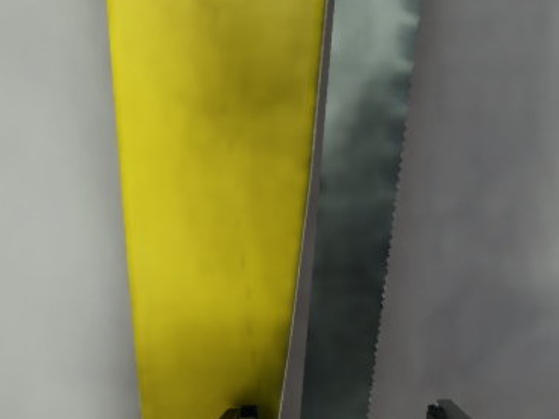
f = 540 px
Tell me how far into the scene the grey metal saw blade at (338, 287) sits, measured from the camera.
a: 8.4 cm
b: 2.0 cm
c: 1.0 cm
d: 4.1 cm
a: 8.4 cm

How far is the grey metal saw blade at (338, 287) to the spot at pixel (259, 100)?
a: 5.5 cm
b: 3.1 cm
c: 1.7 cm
b: 3.1 cm

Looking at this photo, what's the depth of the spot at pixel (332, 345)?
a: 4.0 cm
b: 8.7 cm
b: 8.7 cm

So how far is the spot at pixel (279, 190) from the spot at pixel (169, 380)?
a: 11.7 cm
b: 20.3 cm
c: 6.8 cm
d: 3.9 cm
d: 3.9 cm

